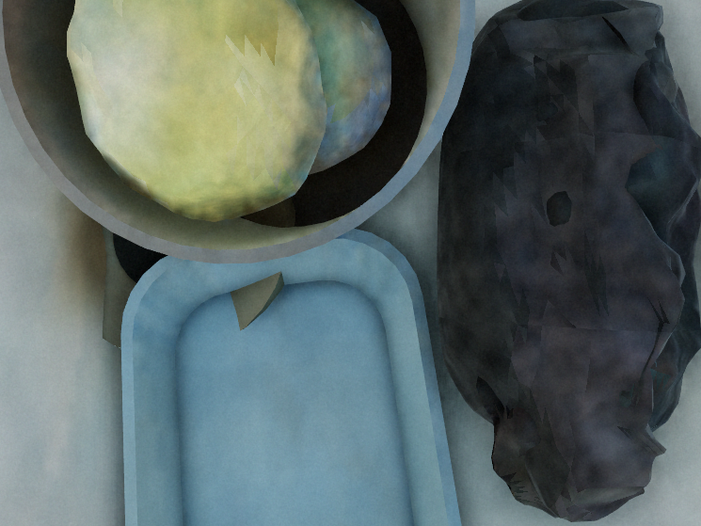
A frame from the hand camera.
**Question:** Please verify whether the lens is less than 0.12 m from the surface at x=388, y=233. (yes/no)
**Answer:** No.

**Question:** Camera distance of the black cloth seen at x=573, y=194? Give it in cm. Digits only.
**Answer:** 12.5

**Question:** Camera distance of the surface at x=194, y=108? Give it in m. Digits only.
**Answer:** 0.109

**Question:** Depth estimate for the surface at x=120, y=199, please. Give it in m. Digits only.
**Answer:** 0.130

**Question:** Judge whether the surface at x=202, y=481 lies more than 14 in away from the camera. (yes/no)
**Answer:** No.

